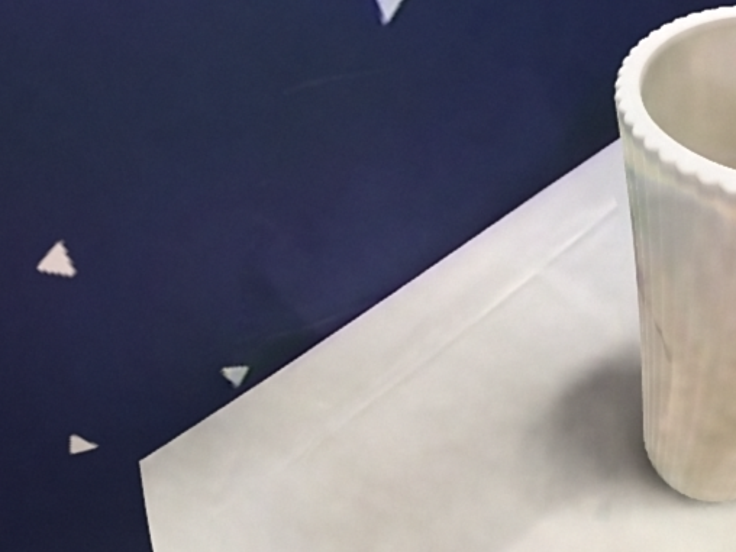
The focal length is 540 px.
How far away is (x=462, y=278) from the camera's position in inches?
14.10

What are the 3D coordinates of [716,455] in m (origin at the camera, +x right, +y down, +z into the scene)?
(0.121, 0.066, 0.155)

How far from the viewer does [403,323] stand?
0.357 metres

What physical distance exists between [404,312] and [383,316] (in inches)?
0.63

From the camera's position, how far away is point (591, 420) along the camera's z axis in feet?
0.848

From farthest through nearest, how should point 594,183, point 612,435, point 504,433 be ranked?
1. point 594,183
2. point 504,433
3. point 612,435

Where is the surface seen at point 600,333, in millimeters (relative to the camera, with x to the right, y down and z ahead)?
(132, 34, 287)

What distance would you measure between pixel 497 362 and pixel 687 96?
0.211m

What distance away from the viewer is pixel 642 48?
0.354ft

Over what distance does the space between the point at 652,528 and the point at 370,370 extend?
197 millimetres

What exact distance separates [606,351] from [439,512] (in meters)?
0.128

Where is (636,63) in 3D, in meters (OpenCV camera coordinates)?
(0.061, -0.049, 0.105)

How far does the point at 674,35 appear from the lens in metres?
0.108

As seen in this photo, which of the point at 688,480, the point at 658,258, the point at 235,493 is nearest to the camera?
the point at 658,258

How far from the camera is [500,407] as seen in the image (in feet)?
0.946

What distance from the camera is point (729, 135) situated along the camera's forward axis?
0.431 feet

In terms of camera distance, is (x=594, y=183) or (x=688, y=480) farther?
(x=594, y=183)

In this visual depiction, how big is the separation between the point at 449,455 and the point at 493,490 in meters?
0.033

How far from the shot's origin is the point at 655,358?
147 millimetres

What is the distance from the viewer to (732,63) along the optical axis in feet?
0.372

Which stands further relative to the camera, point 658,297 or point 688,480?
point 688,480

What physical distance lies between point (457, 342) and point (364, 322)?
7.3 centimetres

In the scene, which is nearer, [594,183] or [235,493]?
[235,493]
